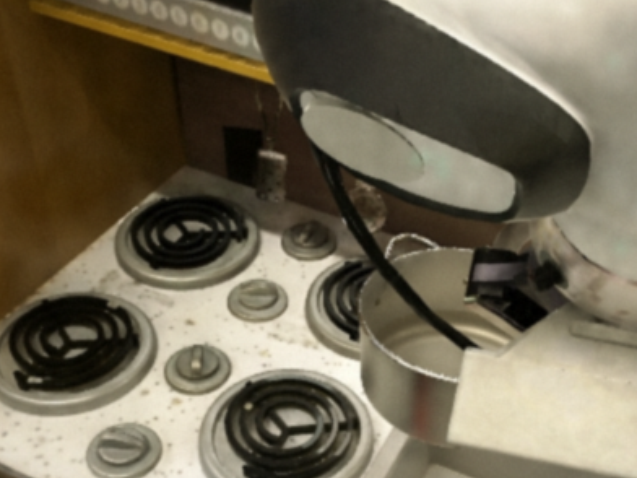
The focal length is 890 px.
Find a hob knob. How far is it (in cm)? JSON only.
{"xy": [122, 446], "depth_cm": 66.2}
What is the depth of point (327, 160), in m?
0.367
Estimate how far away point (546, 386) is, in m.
0.336
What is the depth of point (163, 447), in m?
0.683
